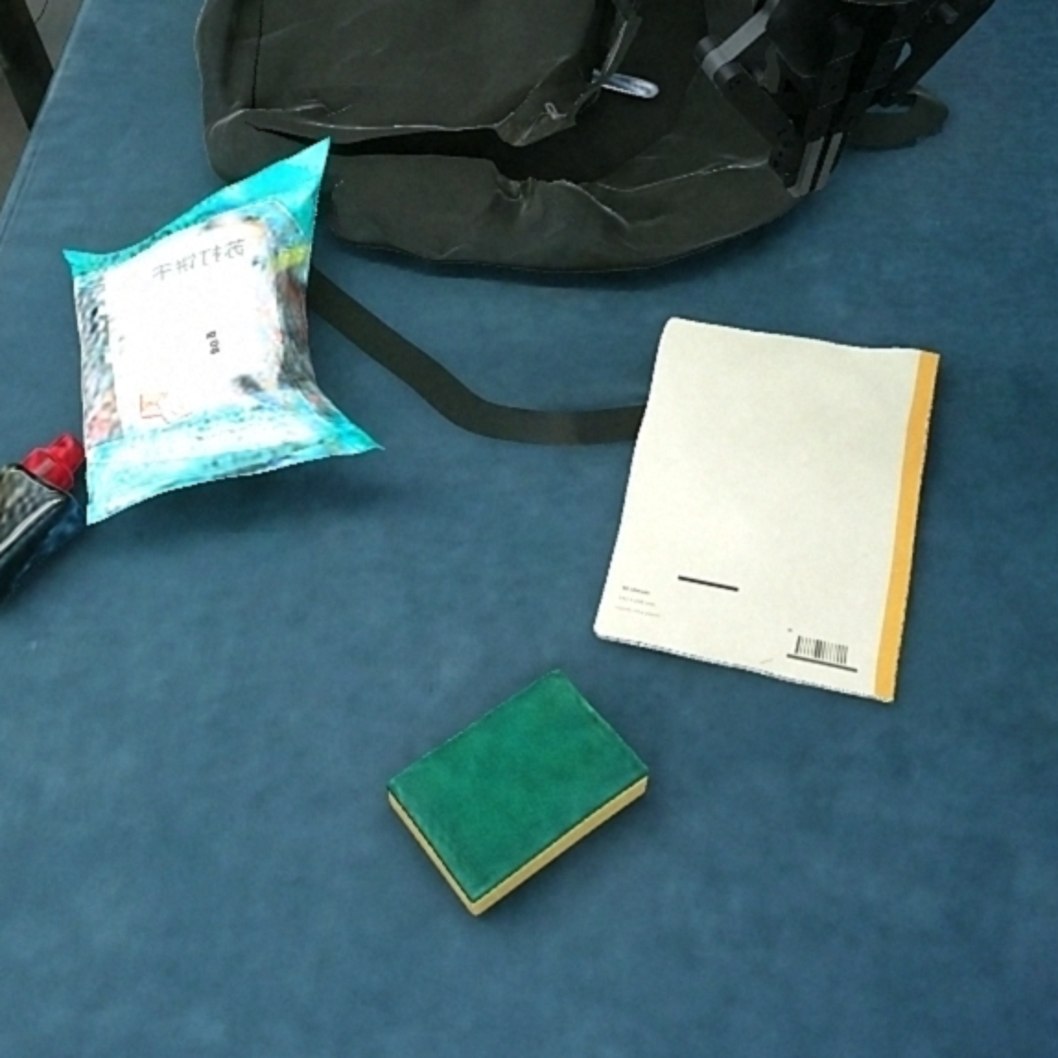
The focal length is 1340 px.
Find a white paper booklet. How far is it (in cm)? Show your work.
Pixel: (764, 579)
Opposite edges: (630, 468), (915, 528)
Apparent size = √((915 − 630)² + (528 − 468)²) = 291 px
Physical size ≈ 14.4 cm
Depth = focal length × physical size / apparent size = 1340 × 14.4 / 291 = 66.3 cm
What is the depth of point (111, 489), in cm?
70.6
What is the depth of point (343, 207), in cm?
80.3
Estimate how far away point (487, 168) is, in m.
0.816
